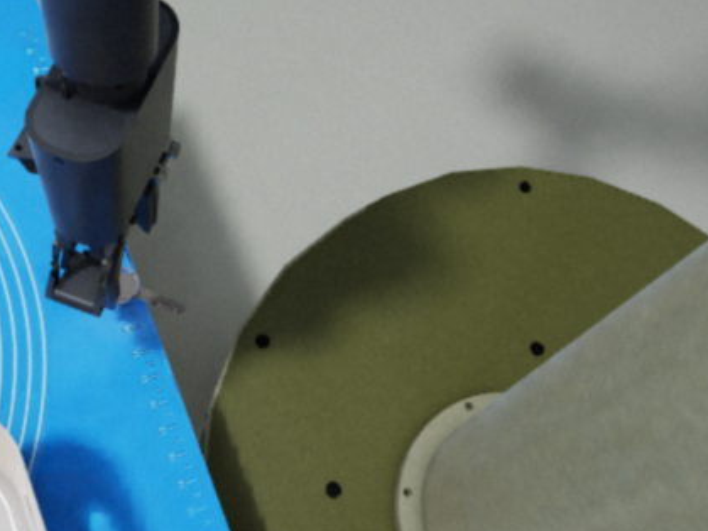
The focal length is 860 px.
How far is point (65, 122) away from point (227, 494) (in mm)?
363

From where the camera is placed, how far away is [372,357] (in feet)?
2.358

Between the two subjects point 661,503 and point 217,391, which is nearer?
point 661,503

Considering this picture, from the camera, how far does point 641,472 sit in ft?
1.240

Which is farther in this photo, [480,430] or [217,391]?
[217,391]

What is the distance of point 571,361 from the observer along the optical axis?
1.496ft

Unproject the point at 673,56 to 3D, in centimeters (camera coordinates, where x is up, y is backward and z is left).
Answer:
(34.1, -142.8, -52.1)

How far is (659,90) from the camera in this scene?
4.563ft

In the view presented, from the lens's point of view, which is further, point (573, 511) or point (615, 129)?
point (615, 129)

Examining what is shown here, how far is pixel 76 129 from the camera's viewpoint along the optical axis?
0.373 metres

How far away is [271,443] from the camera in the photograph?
2.202ft

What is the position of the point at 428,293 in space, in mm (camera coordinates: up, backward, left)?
(-24, -755, -64)

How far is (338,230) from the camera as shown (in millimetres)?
761

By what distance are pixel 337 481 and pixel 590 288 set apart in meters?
0.296

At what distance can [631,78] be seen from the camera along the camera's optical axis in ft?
4.554

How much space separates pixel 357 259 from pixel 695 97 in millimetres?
885

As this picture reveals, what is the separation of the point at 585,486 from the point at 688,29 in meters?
1.236
